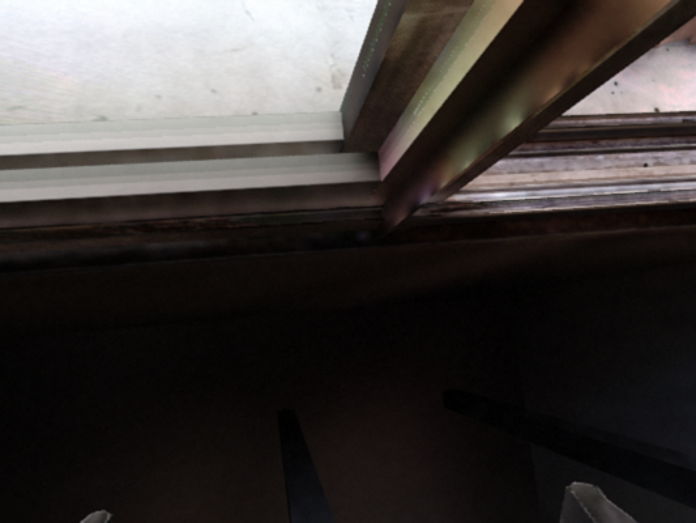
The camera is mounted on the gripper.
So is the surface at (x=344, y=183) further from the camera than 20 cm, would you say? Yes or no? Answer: Yes
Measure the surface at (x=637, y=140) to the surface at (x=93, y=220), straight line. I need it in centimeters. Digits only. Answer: 40.2
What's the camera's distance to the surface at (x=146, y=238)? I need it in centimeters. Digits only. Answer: 32.1
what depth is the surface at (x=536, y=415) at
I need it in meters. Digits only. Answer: 0.987
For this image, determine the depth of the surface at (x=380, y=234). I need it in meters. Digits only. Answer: 0.352
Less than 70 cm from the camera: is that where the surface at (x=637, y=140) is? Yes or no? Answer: Yes
